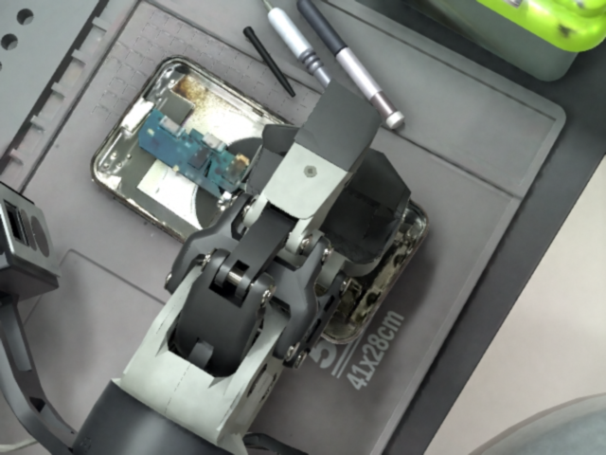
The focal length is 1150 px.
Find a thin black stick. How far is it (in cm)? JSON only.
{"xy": [262, 49], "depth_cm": 50.9}
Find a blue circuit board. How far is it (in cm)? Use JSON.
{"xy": [184, 151], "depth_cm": 50.5}
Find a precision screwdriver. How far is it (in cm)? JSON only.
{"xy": [276, 19], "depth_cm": 51.1}
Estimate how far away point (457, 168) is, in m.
0.50
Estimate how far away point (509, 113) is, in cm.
50.4
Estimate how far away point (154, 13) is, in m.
0.53
